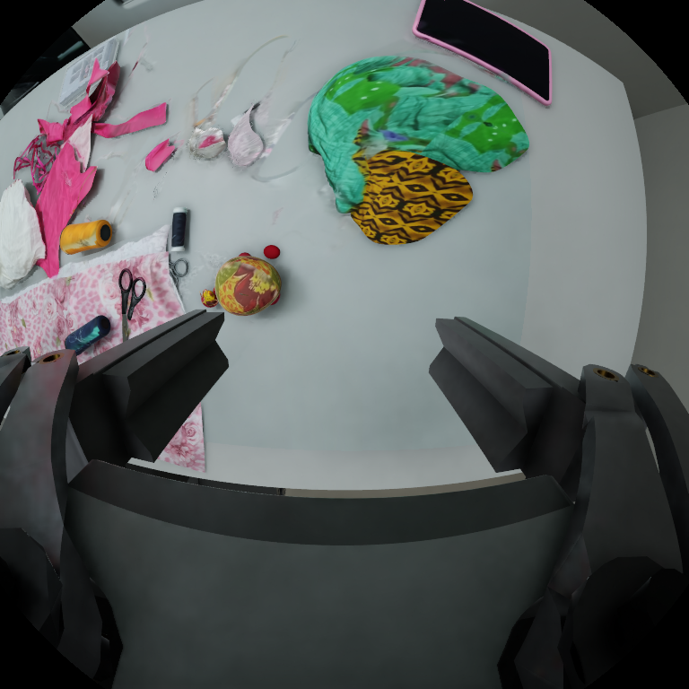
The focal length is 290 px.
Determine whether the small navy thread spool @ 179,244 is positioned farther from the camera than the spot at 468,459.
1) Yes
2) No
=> 2
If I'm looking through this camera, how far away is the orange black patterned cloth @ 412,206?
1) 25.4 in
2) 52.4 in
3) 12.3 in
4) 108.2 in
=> 3
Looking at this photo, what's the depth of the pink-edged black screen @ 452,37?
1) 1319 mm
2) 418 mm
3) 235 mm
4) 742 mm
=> 3
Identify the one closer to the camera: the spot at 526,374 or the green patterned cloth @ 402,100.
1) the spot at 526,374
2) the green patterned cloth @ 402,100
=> 1
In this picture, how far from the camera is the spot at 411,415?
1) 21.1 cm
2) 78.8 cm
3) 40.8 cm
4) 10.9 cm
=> 3
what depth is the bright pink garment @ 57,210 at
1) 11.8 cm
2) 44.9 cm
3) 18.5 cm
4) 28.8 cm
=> 4
